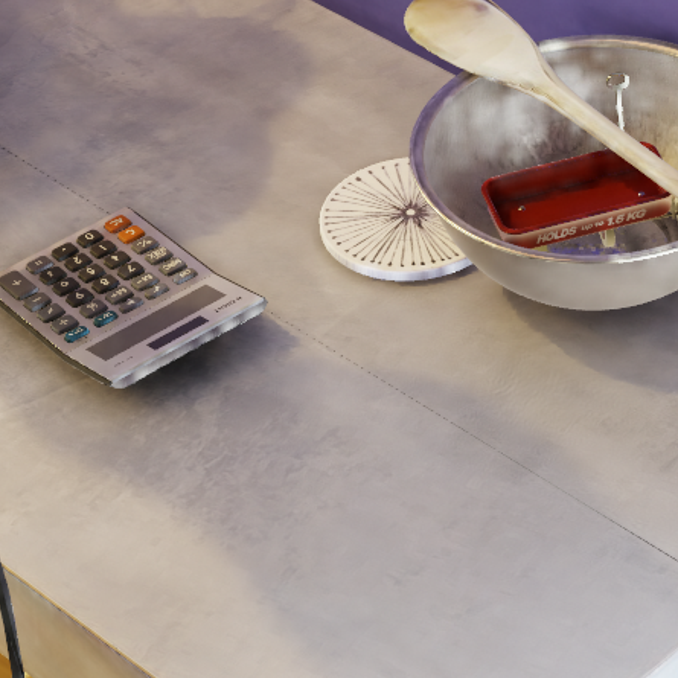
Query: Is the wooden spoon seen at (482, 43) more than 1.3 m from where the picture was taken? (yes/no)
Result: yes
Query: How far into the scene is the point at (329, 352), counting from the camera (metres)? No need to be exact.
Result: It's 1.6 m away.
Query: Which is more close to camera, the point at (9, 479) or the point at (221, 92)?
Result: The closer one is the point at (9, 479).
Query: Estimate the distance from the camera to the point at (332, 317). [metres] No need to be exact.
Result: Its depth is about 1.6 m.
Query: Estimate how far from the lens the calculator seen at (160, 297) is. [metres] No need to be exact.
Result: Approximately 1.6 m.
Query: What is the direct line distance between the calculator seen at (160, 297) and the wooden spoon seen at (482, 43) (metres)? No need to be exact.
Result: About 0.2 m.
